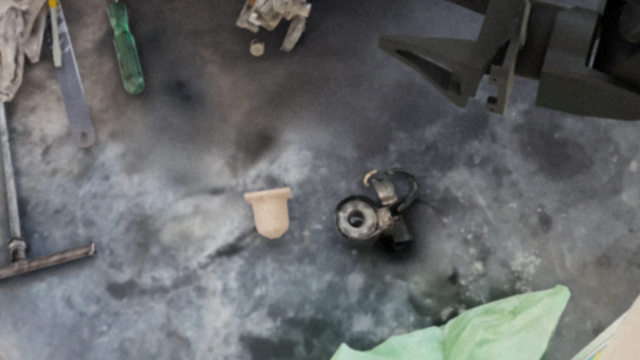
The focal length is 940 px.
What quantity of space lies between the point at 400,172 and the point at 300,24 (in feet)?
0.601

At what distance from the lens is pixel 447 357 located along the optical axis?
0.797 metres

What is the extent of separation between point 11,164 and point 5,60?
10.9 centimetres

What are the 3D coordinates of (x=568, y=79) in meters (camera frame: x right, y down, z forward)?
(0.170, -0.068, 0.641)

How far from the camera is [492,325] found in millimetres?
792

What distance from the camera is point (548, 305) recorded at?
79.6 centimetres

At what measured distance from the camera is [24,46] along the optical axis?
0.950m

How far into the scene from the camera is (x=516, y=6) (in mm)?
656

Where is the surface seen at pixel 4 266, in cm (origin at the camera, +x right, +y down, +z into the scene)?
(-28.9, 8.0, 87.5)

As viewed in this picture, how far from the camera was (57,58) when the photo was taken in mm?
962

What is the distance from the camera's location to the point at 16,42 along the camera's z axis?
0.952 m

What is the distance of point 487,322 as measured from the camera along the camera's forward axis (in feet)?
2.618

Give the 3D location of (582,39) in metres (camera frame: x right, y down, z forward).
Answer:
(0.178, -0.095, 0.639)

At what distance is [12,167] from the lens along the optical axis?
91.4 cm
